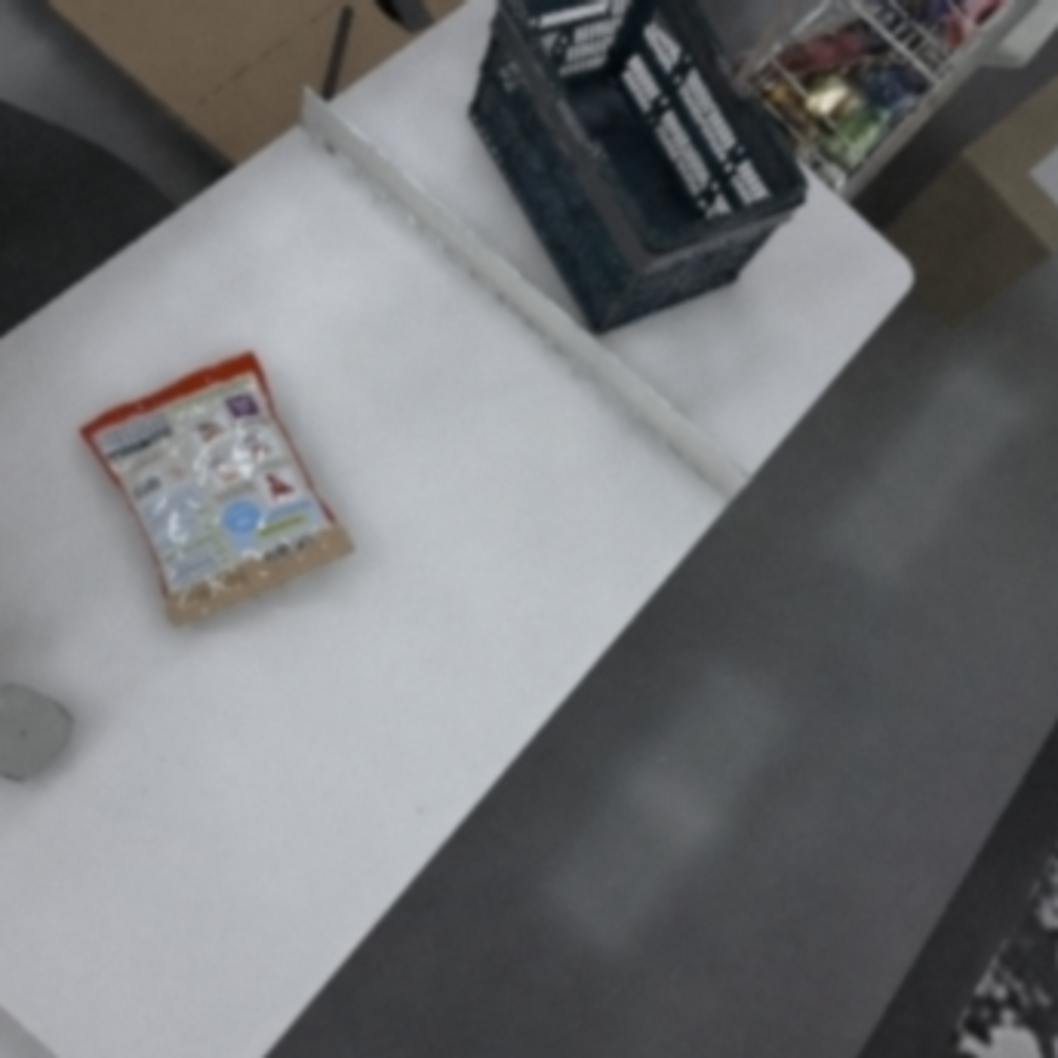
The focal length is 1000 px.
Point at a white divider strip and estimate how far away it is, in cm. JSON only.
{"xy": [573, 349], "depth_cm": 104.1}
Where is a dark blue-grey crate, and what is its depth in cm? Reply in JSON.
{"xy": [622, 216], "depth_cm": 92.9}
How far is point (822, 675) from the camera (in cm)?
188.7
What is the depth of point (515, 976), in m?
1.598
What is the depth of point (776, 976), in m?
1.708
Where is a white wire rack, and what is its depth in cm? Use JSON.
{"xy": [1010, 23], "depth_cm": 131.1}
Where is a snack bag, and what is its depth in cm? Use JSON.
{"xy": [213, 462], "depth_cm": 87.0}
